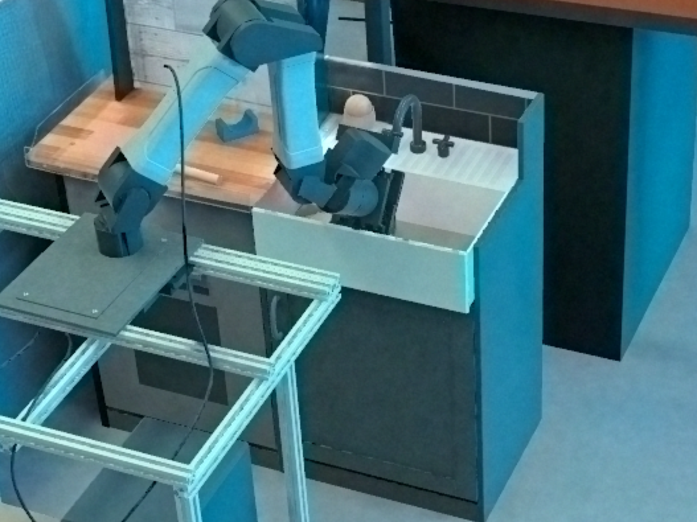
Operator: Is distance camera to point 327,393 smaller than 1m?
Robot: no
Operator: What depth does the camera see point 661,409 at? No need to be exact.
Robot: about 3.1m
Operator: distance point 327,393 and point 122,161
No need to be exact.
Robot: about 0.6m
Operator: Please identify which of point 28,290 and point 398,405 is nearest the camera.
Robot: point 28,290
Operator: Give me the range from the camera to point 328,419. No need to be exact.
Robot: about 2.9m
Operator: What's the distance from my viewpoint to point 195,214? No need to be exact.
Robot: about 2.8m
